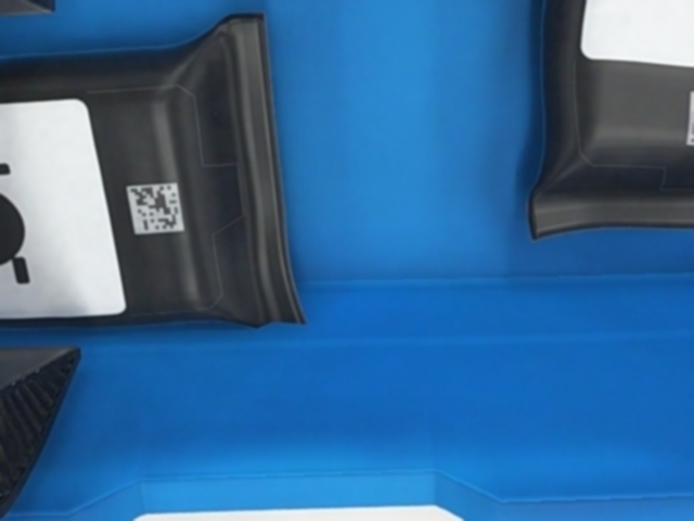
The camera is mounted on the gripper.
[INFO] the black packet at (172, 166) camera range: 7.0 inches.
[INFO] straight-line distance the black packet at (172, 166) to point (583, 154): 3.9 inches.
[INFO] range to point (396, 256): 8.6 inches.
